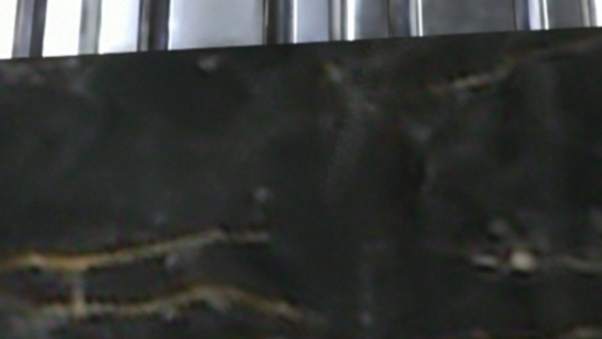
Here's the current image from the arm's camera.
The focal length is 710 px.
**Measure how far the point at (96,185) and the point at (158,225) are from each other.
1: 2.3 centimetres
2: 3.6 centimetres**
1

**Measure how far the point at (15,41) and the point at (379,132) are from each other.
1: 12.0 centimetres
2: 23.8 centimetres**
1

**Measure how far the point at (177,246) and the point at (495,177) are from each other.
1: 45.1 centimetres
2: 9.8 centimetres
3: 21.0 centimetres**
2

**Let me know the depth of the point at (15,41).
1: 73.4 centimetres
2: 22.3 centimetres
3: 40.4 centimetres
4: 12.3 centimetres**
2

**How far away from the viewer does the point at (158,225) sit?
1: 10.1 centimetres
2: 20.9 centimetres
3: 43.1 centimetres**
2

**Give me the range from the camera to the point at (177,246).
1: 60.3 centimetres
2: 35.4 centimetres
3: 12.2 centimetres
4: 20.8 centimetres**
4

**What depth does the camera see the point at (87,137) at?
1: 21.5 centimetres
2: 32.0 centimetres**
1

